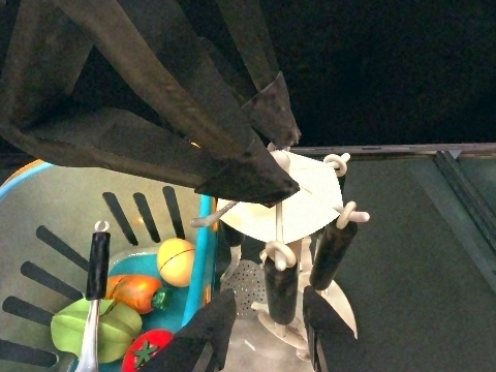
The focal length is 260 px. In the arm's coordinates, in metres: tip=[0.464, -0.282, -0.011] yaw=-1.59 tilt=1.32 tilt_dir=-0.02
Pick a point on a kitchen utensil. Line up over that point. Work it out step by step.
Kitchen utensil: pixel (284, 330)
Going straight down, the gripper lands at: (272, 316)
Offset right in the image: about 0.007 m
Offset up in the image: about -0.002 m
Image right, in the arm's axes = (cos(yaw), sin(yaw)) = (cos(-1.59), sin(-1.59)) = (-0.019, -1.000)
Image up, in the arm's axes = (-sin(yaw), cos(yaw)) = (1.000, -0.019)
Move = offset right * image right + offset up * image up = 0.007 * (-0.019, -1.000) + (-0.002) * (1.000, -0.019) = (-0.002, -0.007) m
New position = tip + move = (0.464, -0.282) + (-0.002, -0.007) = (0.462, -0.289) m
Distance to move = sqrt((-0.002)^2 + (-0.007)^2) = 0.007 m
Lined up to begin with (within 0.02 m)? 0.007 < 0.02, so yes
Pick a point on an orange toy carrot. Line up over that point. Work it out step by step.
Orange toy carrot: pixel (131, 289)
Going straight down, the gripper lands at: (272, 316)
Offset right in the image: about -0.139 m
Offset up in the image: about 0.056 m
Image right, in the arm's axes = (cos(yaw), sin(yaw)) = (cos(-1.59), sin(-1.59)) = (-0.019, -1.000)
Image up, in the arm's axes = (-sin(yaw), cos(yaw)) = (1.000, -0.019)
Move = offset right * image right + offset up * image up = -0.139 * (-0.019, -1.000) + 0.056 * (1.000, -0.019) = (0.059, 0.138) m
New position = tip + move = (0.464, -0.282) + (0.059, 0.138) = (0.523, -0.144) m
Distance to move = sqrt(0.059^2 + 0.138^2) = 0.150 m
Lined up to begin with (within 0.02 m)? 0.150 >= 0.02, so no
